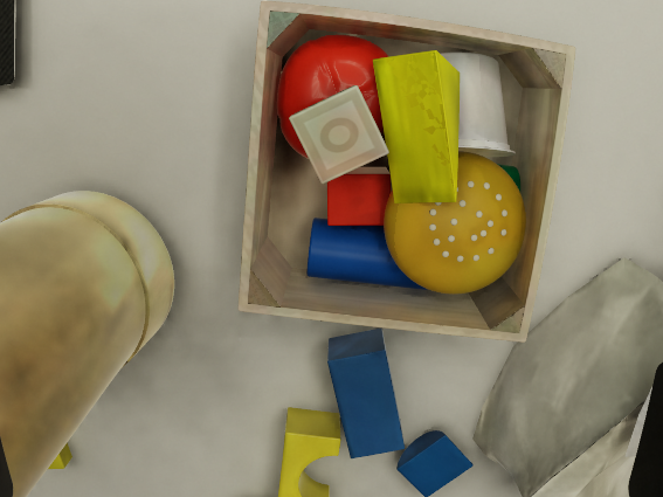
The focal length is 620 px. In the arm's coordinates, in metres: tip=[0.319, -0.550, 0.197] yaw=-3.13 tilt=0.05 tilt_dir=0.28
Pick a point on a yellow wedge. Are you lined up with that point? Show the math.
Yellow wedge: pixel (420, 117)
Spot straight below the gripper: (336, 184)
Error right in the picture ~ 0.034 m
Error up in the picture ~ 0.033 m
Picture right, in the arm's axes = (cos(yaw), sin(yaw)) = (cos(-3.13), sin(-3.13)) = (-1.000, -0.012)
Picture up, in the arm's axes = (-sin(yaw), cos(yaw)) = (0.012, -1.000)
Move = error right * picture right + error up * picture up = 0.034 * (-1.000, -0.012) + 0.033 * (0.012, -1.000) = (-0.034, -0.033) m
Target = tip + move = (0.319, -0.550) + (-0.034, -0.033) = (0.285, -0.583) m
Length of the move = sqrt((-0.034)**2 + (-0.033)**2) = 0.047 m
Lined up (within 0.02 m)? 0.047 >= 0.02, so no
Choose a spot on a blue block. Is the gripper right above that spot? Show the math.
Blue block: pixel (359, 370)
Spot straight below the gripper: (336, 184)
Error right in the picture ~ 0.013 m
Error up in the picture ~ -0.092 m
Picture right, in the arm's axes = (cos(yaw), sin(yaw)) = (cos(-3.13), sin(-3.13)) = (-1.000, -0.012)
Picture up, in the arm's axes = (-sin(yaw), cos(yaw)) = (0.012, -1.000)
Move = error right * picture right + error up * picture up = 0.013 * (-1.000, -0.012) + (-0.092) * (0.012, -1.000) = (-0.014, 0.092) m
Target = tip + move = (0.319, -0.550) + (-0.014, 0.092) = (0.305, -0.458) m
Length of the move = sqrt((-0.014)**2 + 0.092**2) = 0.093 m
Lined up (within 0.02 m)? 0.093 >= 0.02, so no
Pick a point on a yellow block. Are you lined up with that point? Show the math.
Yellow block: pixel (315, 434)
Spot straight below the gripper: (336, 184)
Error right in the picture ~ -0.010 m
Error up in the picture ~ -0.133 m
Picture right, in the arm's axes = (cos(yaw), sin(yaw)) = (cos(-3.13), sin(-3.13)) = (-1.000, -0.012)
Picture up, in the arm's axes = (-sin(yaw), cos(yaw)) = (0.012, -1.000)
Move = error right * picture right + error up * picture up = -0.010 * (-1.000, -0.012) + (-0.133) * (0.012, -1.000) = (0.008, 0.133) m
Target = tip + move = (0.319, -0.550) + (0.008, 0.133) = (0.327, -0.417) m
Length of the move = sqrt(0.008**2 + 0.133**2) = 0.133 m
Lined up (within 0.02 m)? 0.133 >= 0.02, so no
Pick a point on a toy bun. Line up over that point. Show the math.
Toy bun: pixel (447, 249)
Spot straight below the gripper: (336, 184)
Error right in the picture ~ 0.049 m
Error up in the picture ~ -0.024 m
Picture right, in the arm's axes = (cos(yaw), sin(yaw)) = (cos(-3.13), sin(-3.13)) = (-1.000, -0.012)
Picture up, in the arm's axes = (-sin(yaw), cos(yaw)) = (0.012, -1.000)
Move = error right * picture right + error up * picture up = 0.049 * (-1.000, -0.012) + (-0.024) * (0.012, -1.000) = (-0.049, 0.023) m
Target = tip + move = (0.319, -0.550) + (-0.049, 0.023) = (0.270, -0.527) m
Length of the move = sqrt((-0.049)**2 + 0.023**2) = 0.054 m
Lined up before moving (within 0.02 m)? 0.054 >= 0.02, so no
